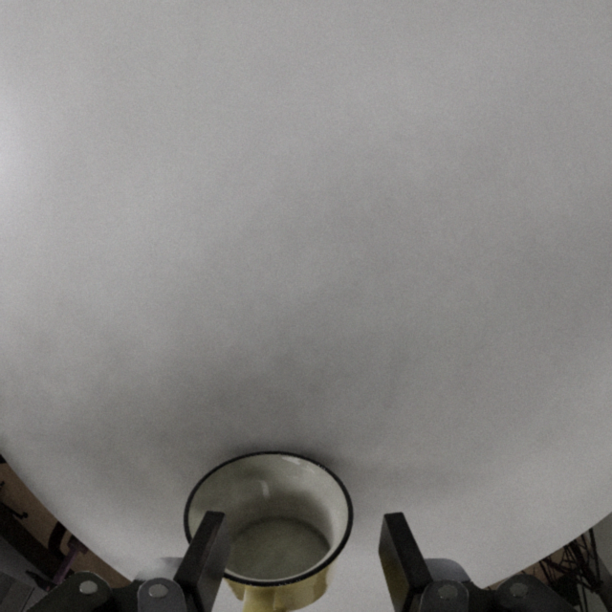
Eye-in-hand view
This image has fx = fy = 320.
### how much distance between gripper fingers and the point at column 408, row 82
I need it in cm.
20.8 centimetres

### I need the approach-axis distance from the fingertips to the point at column 228, row 100. I need it in cm.
4.0 centimetres

### how far ahead along the gripper direction is the point at column 485, row 325
I need it in cm.
7.4 centimetres

